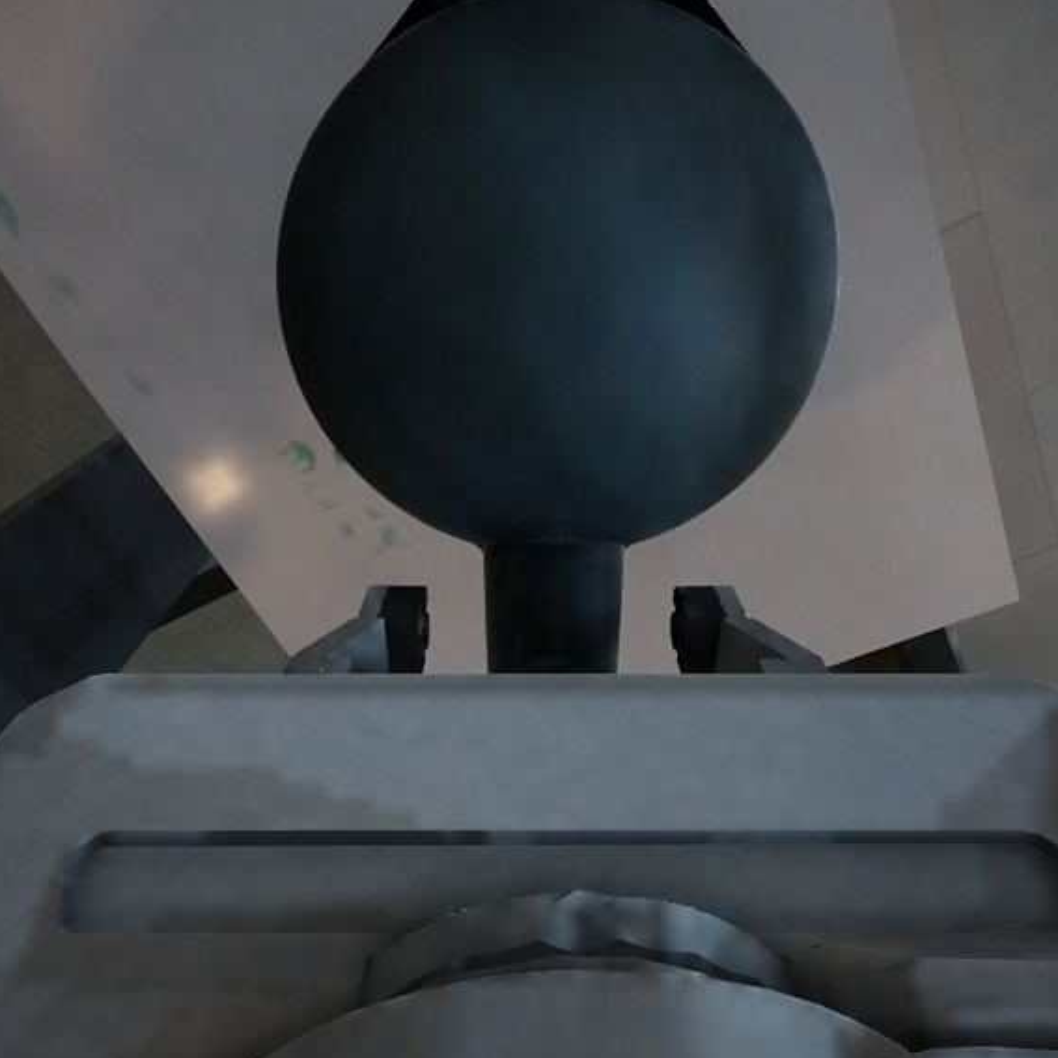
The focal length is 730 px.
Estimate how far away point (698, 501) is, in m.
0.15
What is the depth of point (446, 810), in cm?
11.3
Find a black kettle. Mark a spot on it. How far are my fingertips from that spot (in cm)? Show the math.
Where the fingertips would meet: at (550, 604), depth ≈ 19.5 cm
Black kettle: at (562, 293), depth ≈ 12.9 cm
Ahead = object depth − fingertip depth = 12.9 − 19.5 = -6.6 cm
Right of the fingertips ≈ 0.0 cm
Down from the fingertips ≈ -6.4 cm
Total distance = √(ahead² + right² + down²) = √((-6.6)² + 0.0² + (-6.4)²) = 9.2 cm
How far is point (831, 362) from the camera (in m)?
0.36
